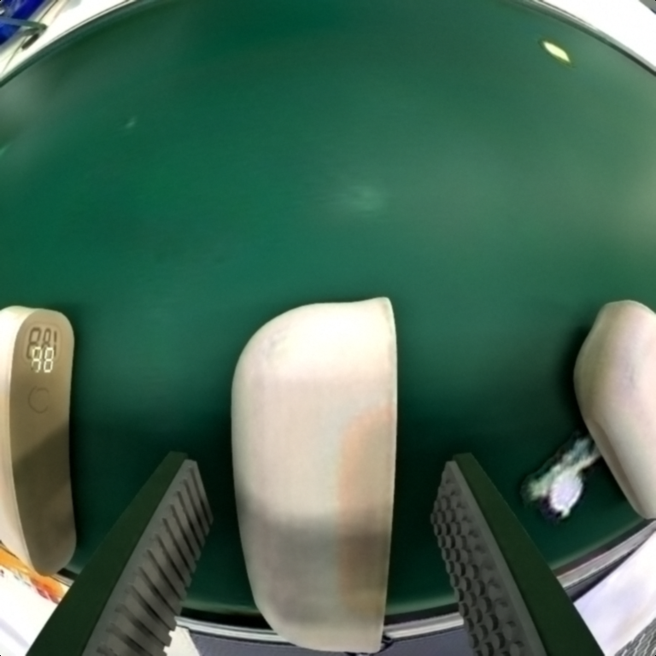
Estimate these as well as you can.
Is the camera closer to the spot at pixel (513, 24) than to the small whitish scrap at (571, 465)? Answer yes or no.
No

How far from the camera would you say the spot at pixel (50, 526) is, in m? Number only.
0.075

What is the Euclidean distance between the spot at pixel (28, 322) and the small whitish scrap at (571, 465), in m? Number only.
0.203

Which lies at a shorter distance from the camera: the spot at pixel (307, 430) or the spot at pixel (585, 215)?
spot at pixel (307, 430)

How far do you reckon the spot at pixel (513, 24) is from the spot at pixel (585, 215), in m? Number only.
0.150

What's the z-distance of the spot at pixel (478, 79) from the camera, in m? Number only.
0.108

